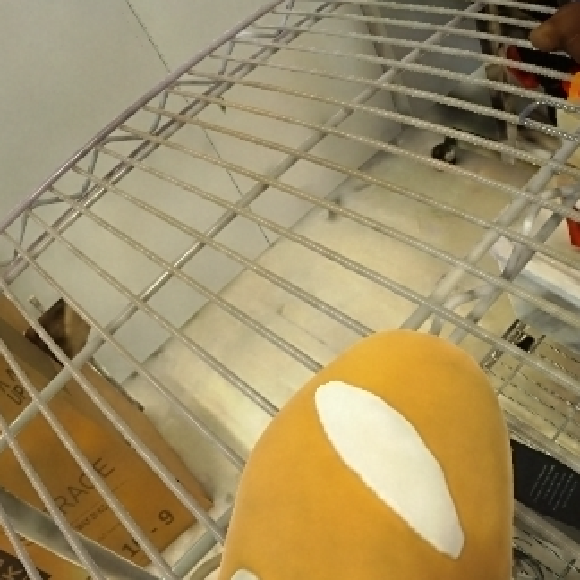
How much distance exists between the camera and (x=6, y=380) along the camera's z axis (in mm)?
688

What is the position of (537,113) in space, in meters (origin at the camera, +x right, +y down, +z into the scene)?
(0.471, -0.348, 1.119)

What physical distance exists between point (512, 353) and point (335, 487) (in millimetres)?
92

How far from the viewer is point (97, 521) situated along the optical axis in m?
0.862

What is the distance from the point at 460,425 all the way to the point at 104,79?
1.006 metres

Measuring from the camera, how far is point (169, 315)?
4.210 feet

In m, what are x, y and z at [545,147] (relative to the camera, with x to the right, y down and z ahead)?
(0.453, -0.265, 1.051)

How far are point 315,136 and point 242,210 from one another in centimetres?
5.7

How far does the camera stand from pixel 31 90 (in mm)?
919

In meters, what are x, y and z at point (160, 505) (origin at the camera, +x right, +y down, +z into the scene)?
(-0.204, 0.334, 0.926)

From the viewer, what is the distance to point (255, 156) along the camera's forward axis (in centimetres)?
125.1

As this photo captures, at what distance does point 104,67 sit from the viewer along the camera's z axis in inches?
38.61

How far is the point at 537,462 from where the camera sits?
614 millimetres

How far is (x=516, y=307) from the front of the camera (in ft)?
2.777

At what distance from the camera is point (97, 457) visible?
81.6 cm
